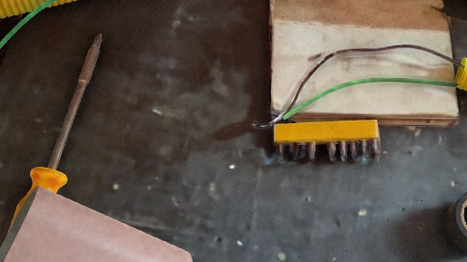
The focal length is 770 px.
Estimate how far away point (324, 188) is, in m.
0.565
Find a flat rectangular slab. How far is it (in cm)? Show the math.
Location: (353, 5)
Edge pixels: (268, 20), (446, 17)
Size in the image = √((446 - 268)² + (20 - 17)²) = 178 px
Physical size ≈ 14.6 cm
Distance = focal length × physical size / size in the image = 770 × 14.6 / 178 = 63.2 cm
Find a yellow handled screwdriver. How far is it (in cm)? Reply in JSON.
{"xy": [50, 179], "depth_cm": 51.7}
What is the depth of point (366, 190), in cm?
56.9
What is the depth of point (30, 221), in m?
0.397
